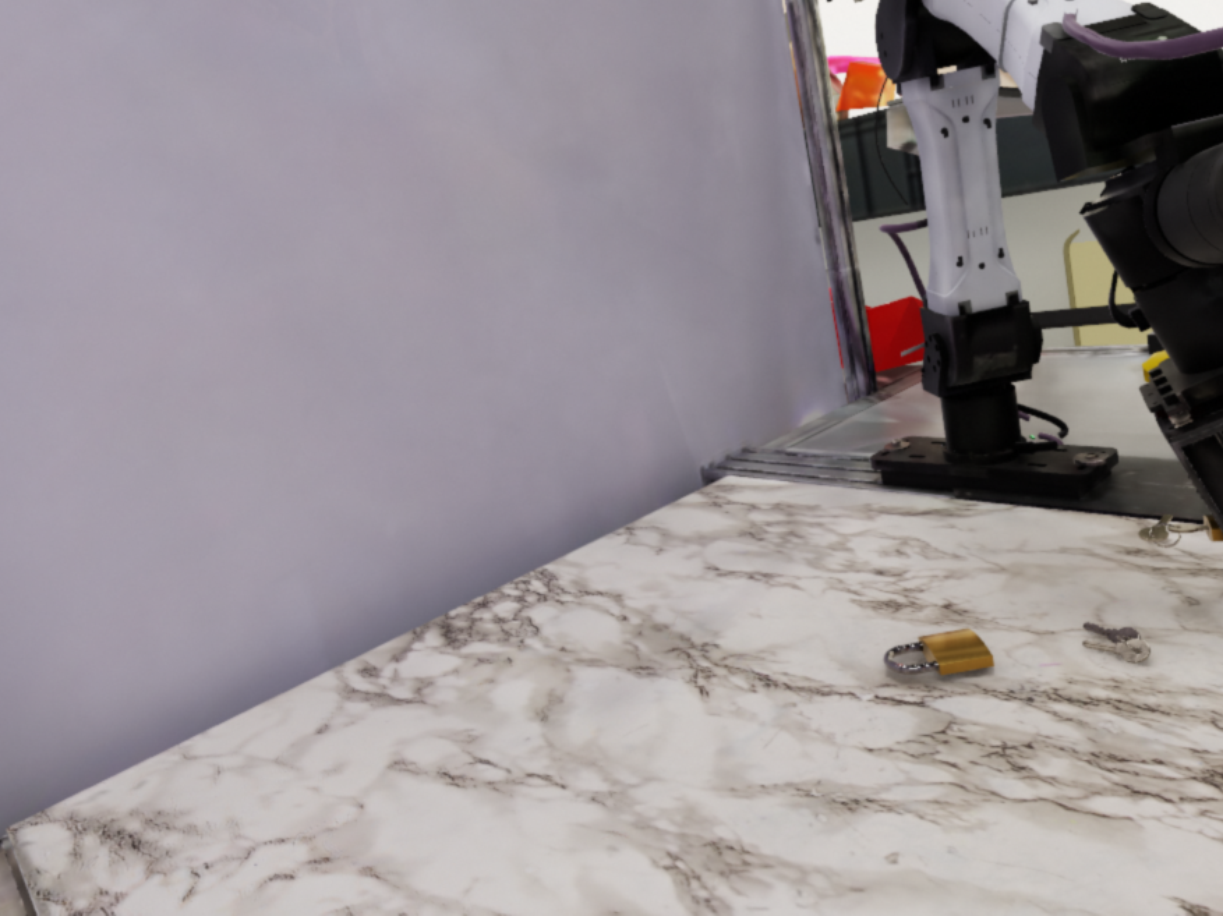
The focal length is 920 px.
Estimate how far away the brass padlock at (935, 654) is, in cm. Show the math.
Real size ≈ 5.9 cm
Edge pixels: (884, 664), (985, 646)
Apparent size = sqrt((985 - 884)^2 + (664 - 646)^2) = 103 px
Depth = focal length * real size / apparent size = 920 * 5.9 / 103 = 52.7 cm
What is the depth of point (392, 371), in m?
0.811
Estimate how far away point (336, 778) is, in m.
0.566
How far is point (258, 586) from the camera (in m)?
0.735
